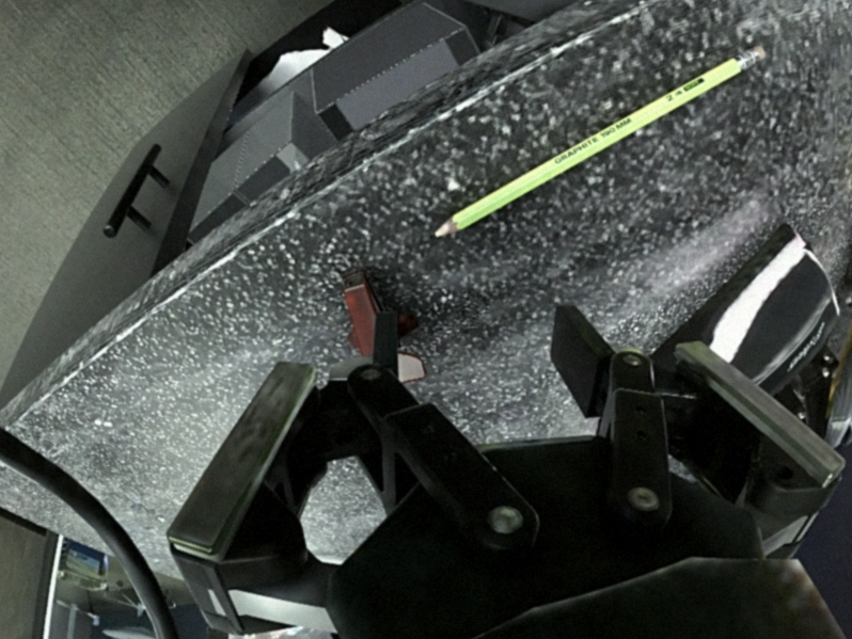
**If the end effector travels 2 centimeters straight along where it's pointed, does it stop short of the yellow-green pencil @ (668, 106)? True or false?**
true

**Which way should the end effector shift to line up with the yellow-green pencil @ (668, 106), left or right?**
right

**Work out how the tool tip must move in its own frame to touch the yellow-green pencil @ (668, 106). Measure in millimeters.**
90 millimeters to the right, 86 millimeters up and 40 millimeters forward

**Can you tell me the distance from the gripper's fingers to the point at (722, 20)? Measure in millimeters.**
179 millimeters

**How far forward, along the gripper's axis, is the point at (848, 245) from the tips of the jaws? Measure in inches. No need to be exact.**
4 inches

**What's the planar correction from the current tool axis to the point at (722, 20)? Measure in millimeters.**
117 millimeters to the right and 131 millimeters up

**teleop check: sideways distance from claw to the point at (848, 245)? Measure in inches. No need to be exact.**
14 inches to the right

